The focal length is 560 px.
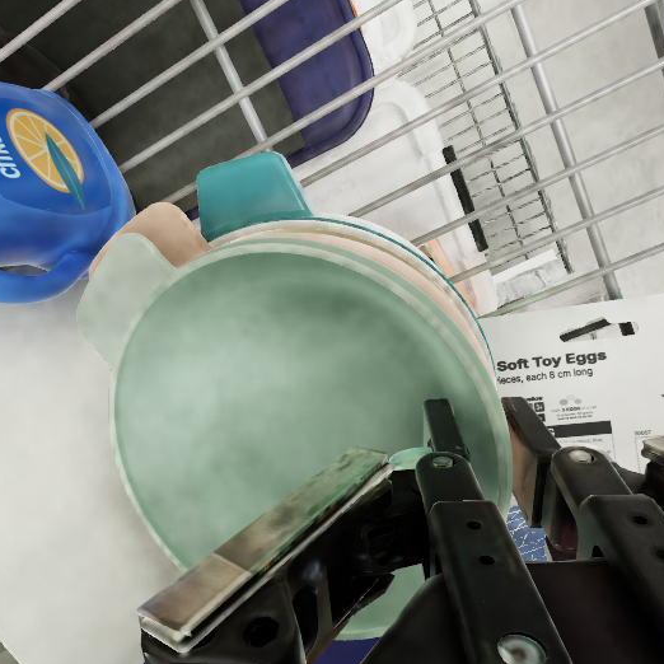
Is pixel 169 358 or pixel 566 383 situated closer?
pixel 169 358

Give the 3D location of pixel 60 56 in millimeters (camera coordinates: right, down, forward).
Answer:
(-282, -284, 622)

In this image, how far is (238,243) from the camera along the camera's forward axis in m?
0.145

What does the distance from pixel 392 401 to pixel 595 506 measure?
88mm

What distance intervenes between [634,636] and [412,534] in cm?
5.0

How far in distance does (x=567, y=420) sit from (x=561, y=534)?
0.099 meters

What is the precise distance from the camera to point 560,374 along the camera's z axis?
0.703 feet

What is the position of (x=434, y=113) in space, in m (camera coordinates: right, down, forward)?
(0.038, -0.080, 0.213)

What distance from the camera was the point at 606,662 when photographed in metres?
0.071

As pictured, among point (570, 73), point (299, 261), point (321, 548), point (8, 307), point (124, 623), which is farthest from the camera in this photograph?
point (570, 73)

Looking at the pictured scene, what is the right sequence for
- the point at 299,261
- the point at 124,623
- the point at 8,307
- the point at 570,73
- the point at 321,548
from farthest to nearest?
1. the point at 570,73
2. the point at 8,307
3. the point at 124,623
4. the point at 299,261
5. the point at 321,548

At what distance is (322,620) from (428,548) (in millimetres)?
29

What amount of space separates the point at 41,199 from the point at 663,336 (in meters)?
0.226

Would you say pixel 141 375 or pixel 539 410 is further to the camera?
pixel 539 410

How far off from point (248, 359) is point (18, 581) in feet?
0.302

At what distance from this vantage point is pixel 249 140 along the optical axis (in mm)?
594

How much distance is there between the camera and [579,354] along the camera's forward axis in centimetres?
21.4

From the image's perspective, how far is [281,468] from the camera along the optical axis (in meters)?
0.197

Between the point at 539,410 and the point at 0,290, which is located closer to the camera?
the point at 0,290

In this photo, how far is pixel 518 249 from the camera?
0.219 m

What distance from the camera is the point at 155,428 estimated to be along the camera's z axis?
0.184 m

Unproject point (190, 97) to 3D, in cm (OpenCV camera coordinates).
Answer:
(-14.3, -23.6, 59.8)

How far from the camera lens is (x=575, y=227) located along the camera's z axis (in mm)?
212
